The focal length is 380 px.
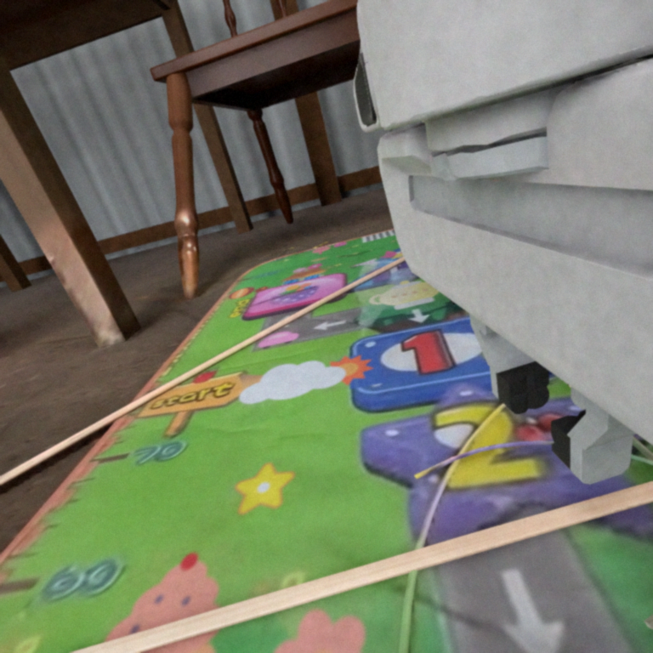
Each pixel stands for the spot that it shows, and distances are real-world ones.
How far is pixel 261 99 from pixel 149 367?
0.920 metres

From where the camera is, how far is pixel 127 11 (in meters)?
1.110

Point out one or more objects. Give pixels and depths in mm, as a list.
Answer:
- pale wooden stick (212, 361): 422 mm
- long pale wooden strip (609, 507): 174 mm

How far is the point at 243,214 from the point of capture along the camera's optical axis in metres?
1.339

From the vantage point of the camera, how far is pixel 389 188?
190mm

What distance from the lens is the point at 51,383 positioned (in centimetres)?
51.5

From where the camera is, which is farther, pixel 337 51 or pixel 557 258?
pixel 337 51

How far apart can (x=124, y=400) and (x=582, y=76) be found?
451mm

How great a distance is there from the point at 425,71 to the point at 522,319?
7.2 centimetres

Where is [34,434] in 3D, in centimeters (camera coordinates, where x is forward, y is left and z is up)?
(39.7, 30.2, -11.2)

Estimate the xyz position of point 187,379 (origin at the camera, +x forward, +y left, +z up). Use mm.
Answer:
(404, 146, -56)

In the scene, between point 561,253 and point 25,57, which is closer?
point 561,253

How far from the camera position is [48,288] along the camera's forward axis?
4.422ft

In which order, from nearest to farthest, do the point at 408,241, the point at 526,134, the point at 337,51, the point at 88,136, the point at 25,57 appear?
1. the point at 526,134
2. the point at 408,241
3. the point at 337,51
4. the point at 25,57
5. the point at 88,136

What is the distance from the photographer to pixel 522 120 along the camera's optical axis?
84 millimetres

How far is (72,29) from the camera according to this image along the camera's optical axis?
1.134 metres

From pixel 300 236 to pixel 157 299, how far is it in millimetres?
405

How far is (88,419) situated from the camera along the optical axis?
1.303 feet
